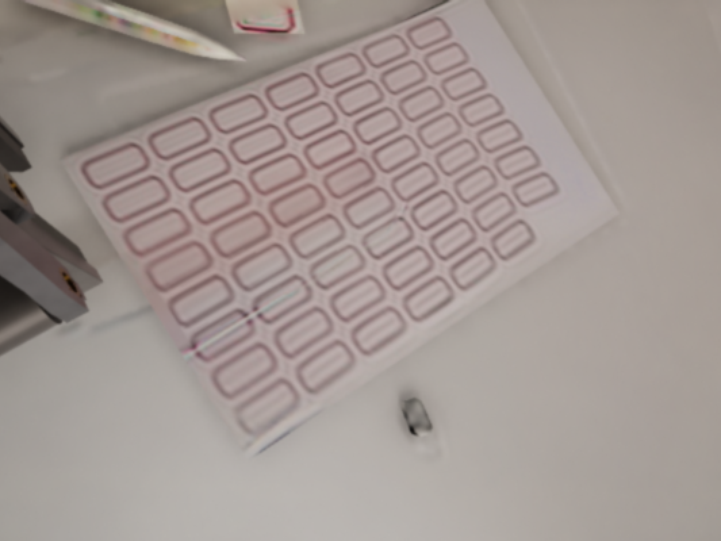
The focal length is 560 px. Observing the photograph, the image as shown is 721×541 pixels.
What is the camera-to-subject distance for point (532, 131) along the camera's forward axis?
25.5 cm

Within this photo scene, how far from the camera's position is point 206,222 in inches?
7.98

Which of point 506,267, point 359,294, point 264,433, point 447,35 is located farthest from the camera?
point 447,35

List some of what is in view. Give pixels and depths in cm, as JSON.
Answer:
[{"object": "white label sheet", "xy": [476, 176], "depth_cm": 24.0}, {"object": "white pen", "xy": [112, 19], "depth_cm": 20.7}]

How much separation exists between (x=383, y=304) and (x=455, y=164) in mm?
72

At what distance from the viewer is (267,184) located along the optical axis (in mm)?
213

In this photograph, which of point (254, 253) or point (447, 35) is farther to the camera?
point (447, 35)

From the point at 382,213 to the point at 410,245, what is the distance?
0.017 m

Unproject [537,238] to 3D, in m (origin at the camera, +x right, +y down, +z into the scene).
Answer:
(0.077, -0.014, 0.241)

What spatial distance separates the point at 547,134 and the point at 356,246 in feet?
0.366

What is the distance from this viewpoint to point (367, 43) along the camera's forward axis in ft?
0.797

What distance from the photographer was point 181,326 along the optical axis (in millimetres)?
191

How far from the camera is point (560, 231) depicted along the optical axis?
24.5cm

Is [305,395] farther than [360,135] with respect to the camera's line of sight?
No

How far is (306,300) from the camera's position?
0.205 metres

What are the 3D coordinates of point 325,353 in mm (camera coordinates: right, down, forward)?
(-13, 30, 202)

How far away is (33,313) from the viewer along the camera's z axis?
0.088 m

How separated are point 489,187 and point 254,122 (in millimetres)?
102
